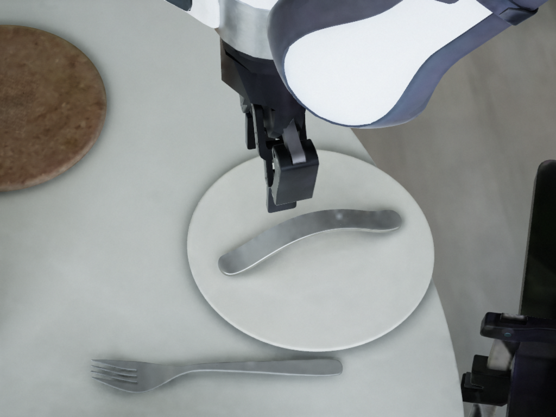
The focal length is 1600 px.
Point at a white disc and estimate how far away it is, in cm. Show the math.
Position in the image: (255, 270)
Endpoints: (189, 265), (432, 237)
Apparent span = √((432 - 189)² + (265 - 237)²) = 245 px
Physical span ≈ 20.1 cm
Distance = focal length · physical span / apparent span = 1600 · 20.1 / 245 = 131.3 cm
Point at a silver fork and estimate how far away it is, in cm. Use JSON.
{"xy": [311, 367], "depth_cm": 124.2}
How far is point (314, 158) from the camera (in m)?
1.067
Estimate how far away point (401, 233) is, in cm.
131.7
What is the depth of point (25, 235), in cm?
130.6
